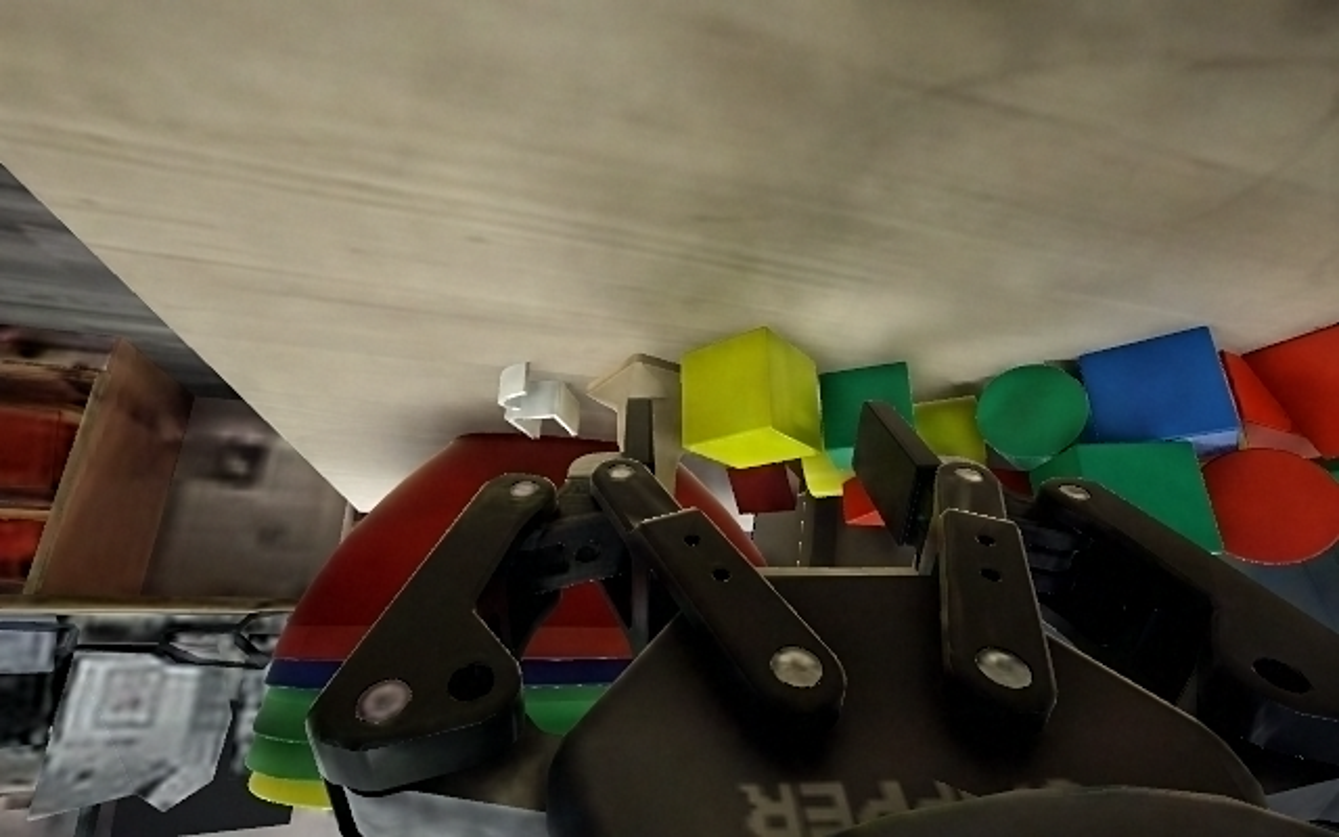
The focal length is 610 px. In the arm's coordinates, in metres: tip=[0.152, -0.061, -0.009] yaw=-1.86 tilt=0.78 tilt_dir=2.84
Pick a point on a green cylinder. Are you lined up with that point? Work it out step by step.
Green cylinder: pixel (1036, 413)
Where the gripper would land, going straight down: (749, 354)
Gap right in the picture ≈ 0.085 m
Gap up in the picture ≈ -0.003 m
Picture right, in the arm's axes = (cos(yaw), sin(yaw)) = (cos(-1.86), sin(-1.86)) = (-0.285, -0.958)
Picture up, in the arm's axes = (-sin(yaw), cos(yaw)) = (0.958, -0.285)
Move = gap right × picture right + gap up × picture up = 0.085 × (-0.285, -0.958) + (-0.003) × (0.958, -0.285) = (-0.027, -0.081) m
Target = tip + move = (0.152, -0.061) + (-0.027, -0.081) = (0.125, -0.142) m
Distance to move = √((-0.027)² + (-0.081)²) = 0.085 m
Lined up (within 0.02 m)? 0.085 ≥ 0.02, so no
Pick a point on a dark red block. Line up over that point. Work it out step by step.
Dark red block: pixel (756, 490)
Where the gripper would land, going straight down: (749, 354)
Gap right in the picture ≈ 0.026 m
Gap up in the picture ≈ -0.135 m
Picture right, in the arm's axes = (cos(yaw), sin(yaw)) = (cos(-1.86), sin(-1.86)) = (-0.285, -0.958)
Picture up, in the arm's axes = (-sin(yaw), cos(yaw)) = (0.958, -0.285)
Move = gap right × picture right + gap up × picture up = 0.026 × (-0.285, -0.958) + (-0.135) × (0.958, -0.285) = (-0.137, 0.014) m
Target = tip + move = (0.152, -0.061) + (-0.137, 0.014) = (0.015, -0.047) m
Distance to move = √((-0.137)² + 0.014²) = 0.138 m
Lined up to begin with (within 0.02 m)? 0.138 ≥ 0.02, so no
